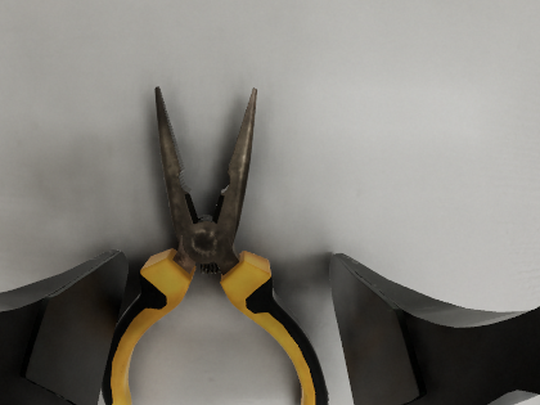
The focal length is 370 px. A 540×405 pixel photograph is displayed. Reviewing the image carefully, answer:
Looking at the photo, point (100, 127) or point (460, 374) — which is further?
point (100, 127)

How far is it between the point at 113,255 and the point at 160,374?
67 millimetres

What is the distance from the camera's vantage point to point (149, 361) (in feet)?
0.516

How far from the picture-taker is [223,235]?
0.134 meters

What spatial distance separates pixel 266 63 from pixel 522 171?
5.26 inches

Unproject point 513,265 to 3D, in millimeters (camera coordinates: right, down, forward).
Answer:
(125, 35, 162)

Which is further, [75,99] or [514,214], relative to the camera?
[514,214]

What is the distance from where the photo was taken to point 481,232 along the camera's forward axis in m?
0.157

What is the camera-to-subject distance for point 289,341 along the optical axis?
14.1 cm

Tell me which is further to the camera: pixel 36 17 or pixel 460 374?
pixel 36 17

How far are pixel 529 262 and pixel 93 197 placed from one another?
0.214 m

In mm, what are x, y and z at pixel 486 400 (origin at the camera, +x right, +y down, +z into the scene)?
(38, 36, 52)

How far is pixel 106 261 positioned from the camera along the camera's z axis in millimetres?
124

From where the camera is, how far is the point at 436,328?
0.235ft

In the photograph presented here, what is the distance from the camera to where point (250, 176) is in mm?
146

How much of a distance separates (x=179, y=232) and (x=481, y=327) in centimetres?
10.5

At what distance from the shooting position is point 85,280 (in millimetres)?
106
